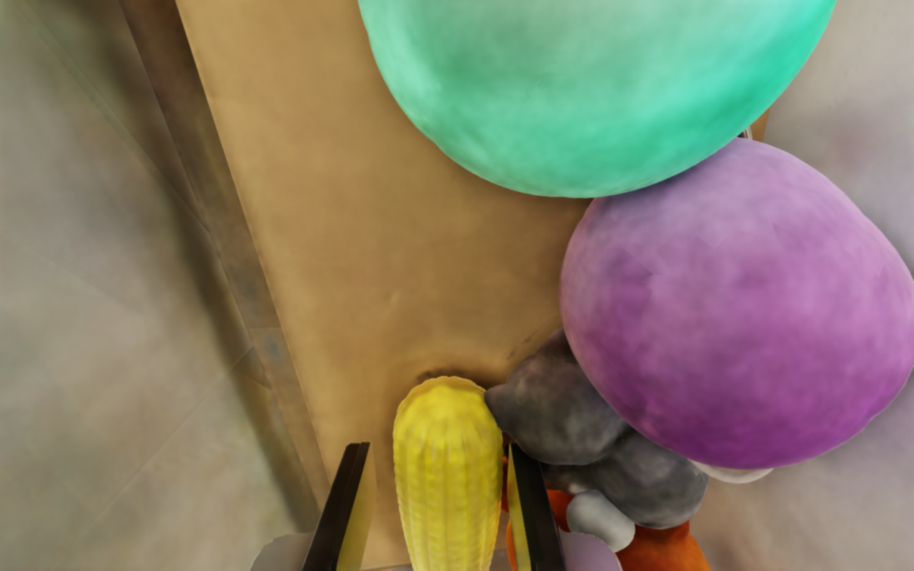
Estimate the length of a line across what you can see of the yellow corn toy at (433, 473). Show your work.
Real size ~ 3.1 cm
Edge pixels: (395, 473), (503, 473)
Size in pixels = 503 - 395 = 108 px
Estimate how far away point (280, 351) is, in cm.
12.7
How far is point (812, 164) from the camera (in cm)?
8.3
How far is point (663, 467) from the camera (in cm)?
9.3
